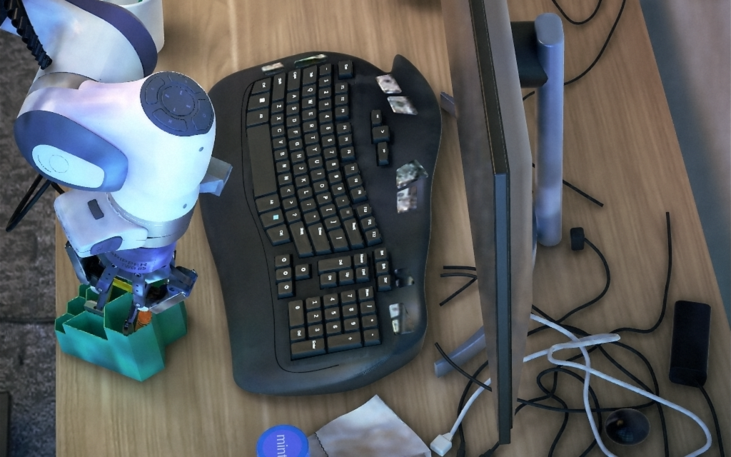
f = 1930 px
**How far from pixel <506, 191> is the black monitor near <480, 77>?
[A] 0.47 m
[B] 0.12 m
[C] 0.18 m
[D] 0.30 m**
[B] 0.12 m

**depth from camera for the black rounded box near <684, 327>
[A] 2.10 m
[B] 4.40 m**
[A] 2.10 m

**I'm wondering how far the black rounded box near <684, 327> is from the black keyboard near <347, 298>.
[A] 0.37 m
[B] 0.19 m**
[A] 0.37 m

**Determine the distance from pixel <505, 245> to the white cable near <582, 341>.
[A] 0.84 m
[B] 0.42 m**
[B] 0.42 m

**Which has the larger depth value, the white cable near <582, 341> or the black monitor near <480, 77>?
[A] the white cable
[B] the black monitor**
[A] the white cable

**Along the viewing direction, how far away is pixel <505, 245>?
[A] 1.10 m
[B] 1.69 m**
[B] 1.69 m

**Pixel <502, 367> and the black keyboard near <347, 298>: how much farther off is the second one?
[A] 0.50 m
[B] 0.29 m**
[B] 0.29 m

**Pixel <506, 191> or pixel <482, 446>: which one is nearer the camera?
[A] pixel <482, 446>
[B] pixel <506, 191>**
[B] pixel <506, 191>

